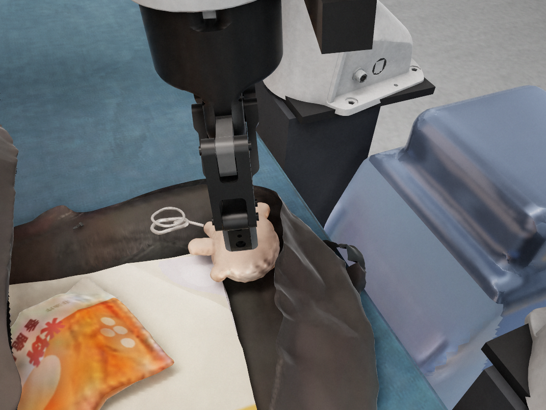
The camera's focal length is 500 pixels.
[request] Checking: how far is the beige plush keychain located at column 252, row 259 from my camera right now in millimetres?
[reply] 395
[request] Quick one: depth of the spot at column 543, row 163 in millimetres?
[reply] 540
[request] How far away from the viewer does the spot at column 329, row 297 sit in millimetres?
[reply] 397
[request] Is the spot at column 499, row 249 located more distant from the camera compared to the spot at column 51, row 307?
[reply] Yes
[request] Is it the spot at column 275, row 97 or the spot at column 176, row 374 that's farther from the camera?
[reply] spot at column 275, row 97
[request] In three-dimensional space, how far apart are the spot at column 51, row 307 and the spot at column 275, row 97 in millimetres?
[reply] 403
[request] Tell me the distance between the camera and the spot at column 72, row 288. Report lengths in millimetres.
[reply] 393
